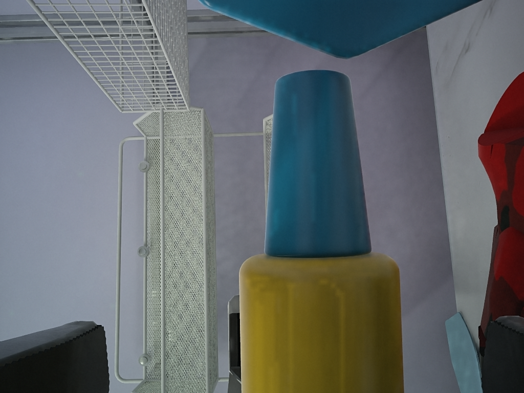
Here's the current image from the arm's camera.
three-part fingertip move to the white wire basket at (175, 24): left 8.8 cm / up 8.3 cm / forward 42.7 cm
the spot at (232, 350) vs the spot at (492, 180) nearest fingers: the spot at (232, 350)
the spot at (481, 360) target offset from fingertips: right 12.3 cm / down 12.1 cm / forward 18.7 cm
